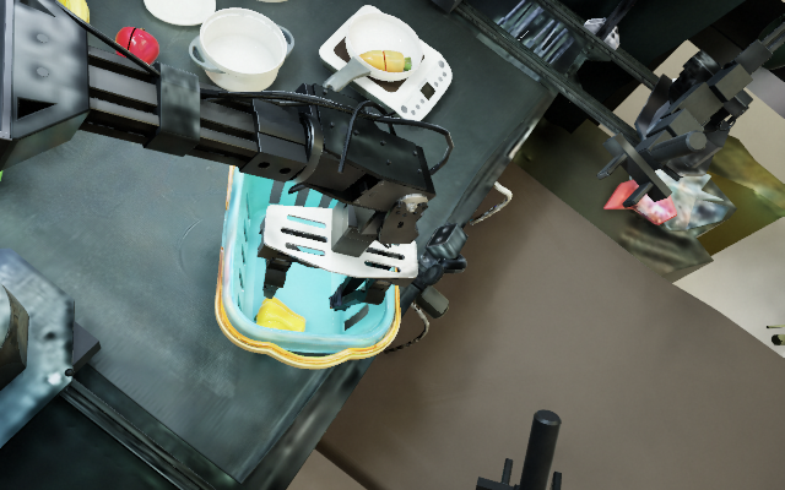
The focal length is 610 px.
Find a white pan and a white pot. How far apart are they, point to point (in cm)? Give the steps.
White pan: pixel (380, 37), depth: about 95.4 cm
White pot: pixel (226, 36), depth: about 88.9 cm
Difference in the image plane: about 22.3 cm
Depth difference = 95.4 - 88.9 = 6.5 cm
Total distance = sqrt(difference in the image plane^2 + depth difference^2) = sqrt(22.3^2 + 6.5^2) = 23.2 cm
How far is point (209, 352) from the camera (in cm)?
69.8
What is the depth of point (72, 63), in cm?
29.7
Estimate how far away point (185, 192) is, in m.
0.774
